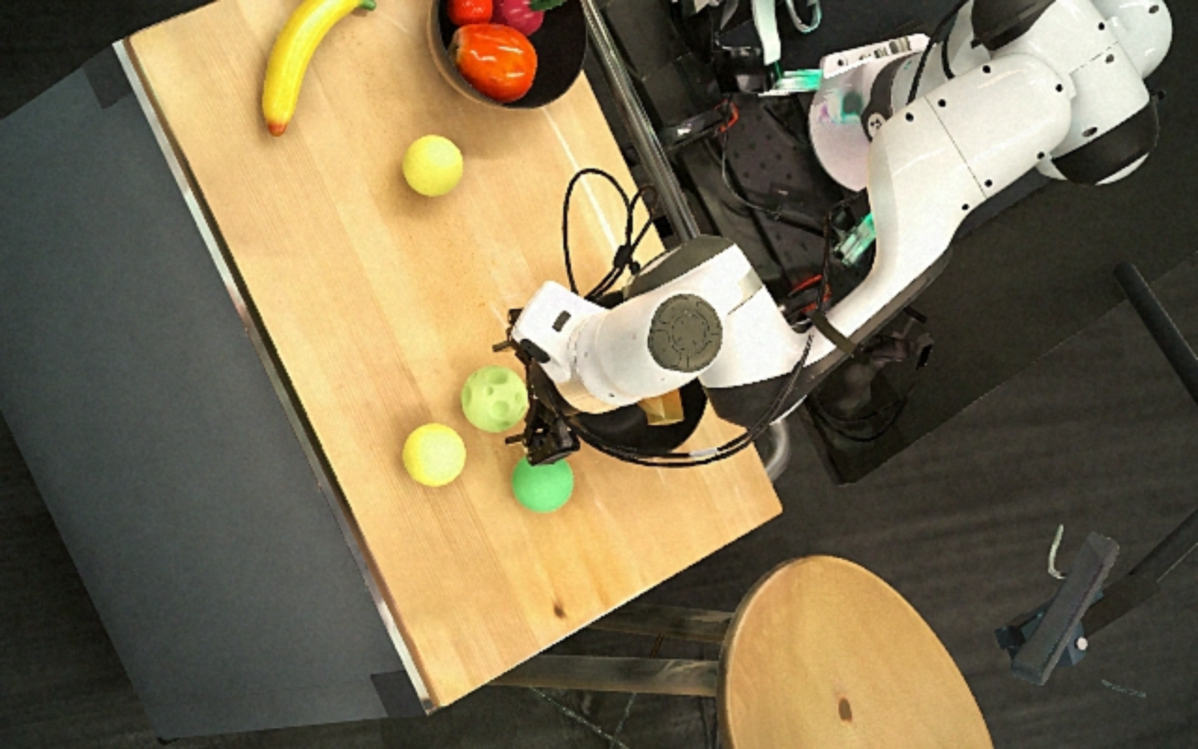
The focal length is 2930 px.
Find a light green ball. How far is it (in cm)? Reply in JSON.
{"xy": [483, 399], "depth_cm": 283.1}
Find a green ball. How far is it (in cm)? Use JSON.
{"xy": [551, 484], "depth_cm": 285.1}
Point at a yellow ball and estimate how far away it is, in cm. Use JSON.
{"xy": [425, 454], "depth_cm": 279.5}
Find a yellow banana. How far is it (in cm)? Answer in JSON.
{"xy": [296, 30], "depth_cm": 280.8}
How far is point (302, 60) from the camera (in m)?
2.81
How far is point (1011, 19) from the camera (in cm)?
262.6
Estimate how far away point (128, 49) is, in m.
2.77
